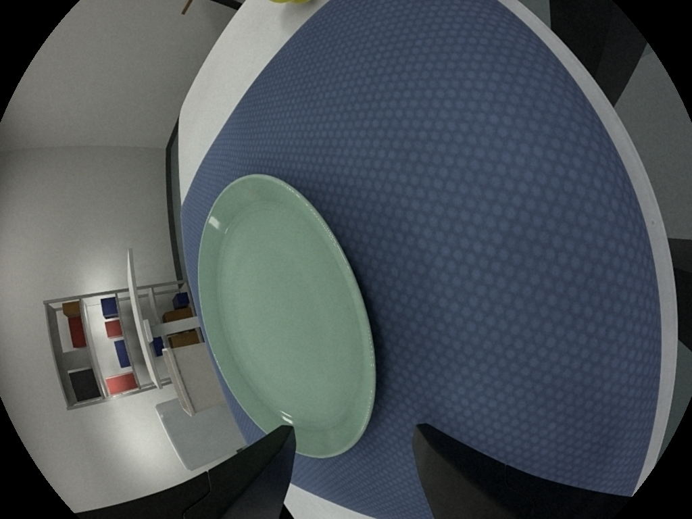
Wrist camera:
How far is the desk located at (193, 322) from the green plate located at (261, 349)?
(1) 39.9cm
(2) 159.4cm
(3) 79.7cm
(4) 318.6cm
(2) 159.4cm
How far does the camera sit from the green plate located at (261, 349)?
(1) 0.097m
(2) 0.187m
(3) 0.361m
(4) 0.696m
(2) 0.187m
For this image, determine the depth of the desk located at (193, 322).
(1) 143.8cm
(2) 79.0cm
(1) 143.8cm
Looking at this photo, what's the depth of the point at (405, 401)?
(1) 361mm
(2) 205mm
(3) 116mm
(3) 116mm
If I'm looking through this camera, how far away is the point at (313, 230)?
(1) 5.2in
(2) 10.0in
(1) 5.2in
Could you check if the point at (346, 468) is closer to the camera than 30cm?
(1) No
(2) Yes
(2) Yes
